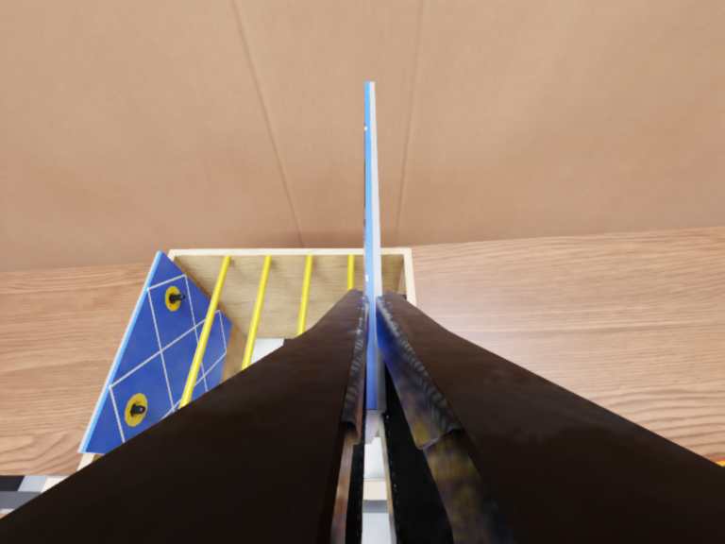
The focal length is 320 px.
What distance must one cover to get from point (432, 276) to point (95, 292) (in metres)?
0.521

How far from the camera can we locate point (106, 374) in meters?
0.417

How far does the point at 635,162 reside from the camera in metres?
0.409

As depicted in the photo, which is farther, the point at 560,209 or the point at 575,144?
the point at 560,209

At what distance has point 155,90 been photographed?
0.298 meters

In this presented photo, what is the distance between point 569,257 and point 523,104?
0.282m

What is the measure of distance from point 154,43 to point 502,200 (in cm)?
42.8

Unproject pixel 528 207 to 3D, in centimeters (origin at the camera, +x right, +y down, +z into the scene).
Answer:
(24.4, -9.5, 46.5)

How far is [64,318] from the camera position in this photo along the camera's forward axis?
18.19 inches

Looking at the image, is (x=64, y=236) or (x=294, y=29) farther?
(x=64, y=236)

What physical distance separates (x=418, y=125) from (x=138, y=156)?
31.5cm

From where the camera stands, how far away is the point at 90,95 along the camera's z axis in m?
0.298

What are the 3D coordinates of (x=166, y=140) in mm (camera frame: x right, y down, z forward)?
(-211, -142, 340)

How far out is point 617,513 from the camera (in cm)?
1.8

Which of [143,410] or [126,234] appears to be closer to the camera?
[143,410]

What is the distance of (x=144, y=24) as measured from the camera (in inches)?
10.07

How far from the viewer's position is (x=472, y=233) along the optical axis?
1.666 ft
